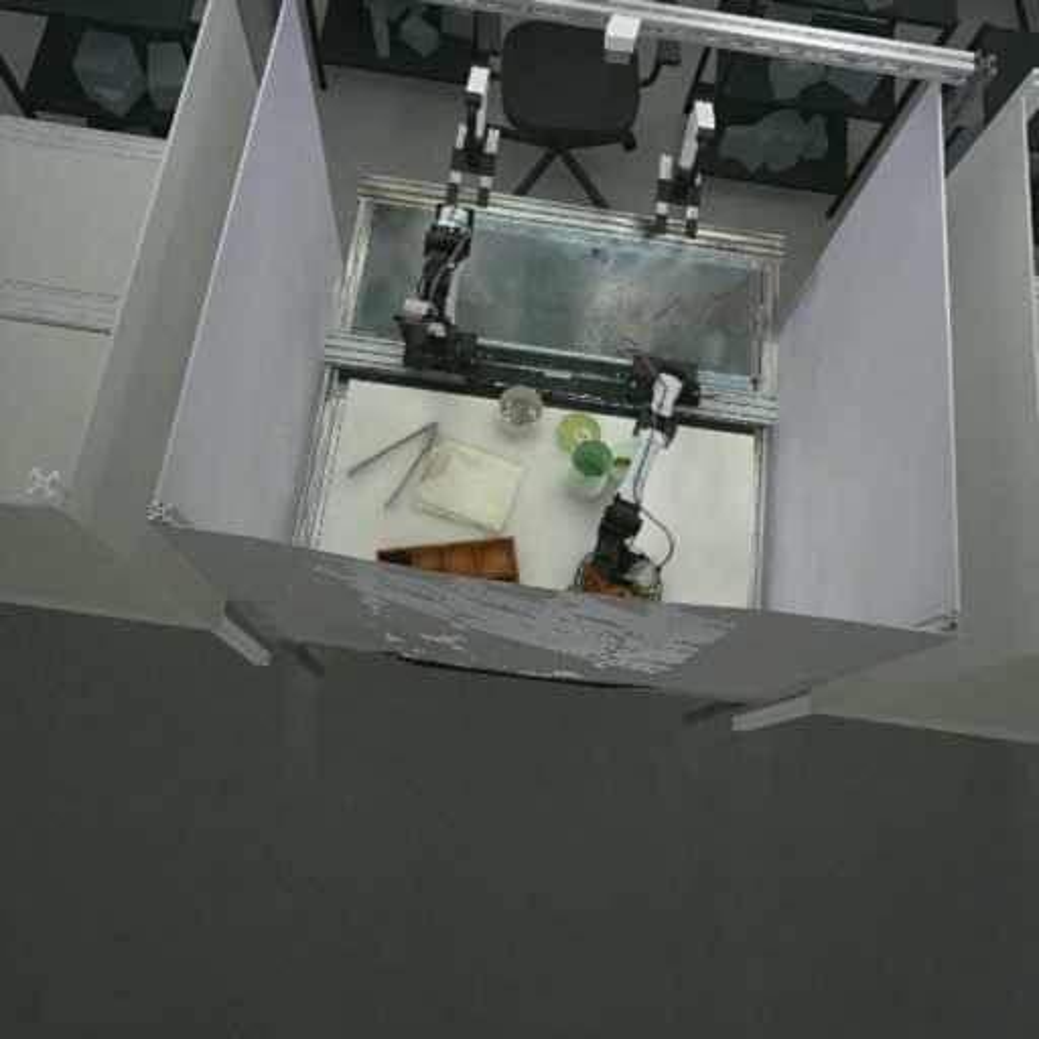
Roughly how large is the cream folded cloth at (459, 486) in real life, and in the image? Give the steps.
Actual span ≈ 25.0 cm
Edge pixels: (422, 474), (513, 504)
Apparent span = √((513 − 422)² + (504 − 474)²) = 96 px
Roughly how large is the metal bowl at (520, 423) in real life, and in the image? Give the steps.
Actual span ≈ 13.4 cm
Edge pixels: (515, 434), (524, 387)
Apparent span = √((524 − 515)² + (434 − 387)²) = 48 px
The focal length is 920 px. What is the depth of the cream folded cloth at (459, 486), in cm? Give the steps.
Distance from the camera = focal length × actual span ÷ apparent span = 920 × 25.0 ÷ 96 = 239.6 cm
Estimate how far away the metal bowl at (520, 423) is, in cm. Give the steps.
Distance from the camera = focal length × actual span ÷ apparent span = 920 × 13.4 ÷ 48 = 256.8 cm
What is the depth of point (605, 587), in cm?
232.1
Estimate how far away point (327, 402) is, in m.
2.498
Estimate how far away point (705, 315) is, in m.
2.604
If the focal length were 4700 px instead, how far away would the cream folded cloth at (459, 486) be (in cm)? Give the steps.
Distance from the camera = focal length × actual span ÷ apparent span = 4700 × 25.0 ÷ 96 = 1224.0 cm
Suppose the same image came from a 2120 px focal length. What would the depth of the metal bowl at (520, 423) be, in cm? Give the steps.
Distance from the camera = focal length × actual span ÷ apparent span = 2120 × 13.4 ÷ 48 = 591.8 cm
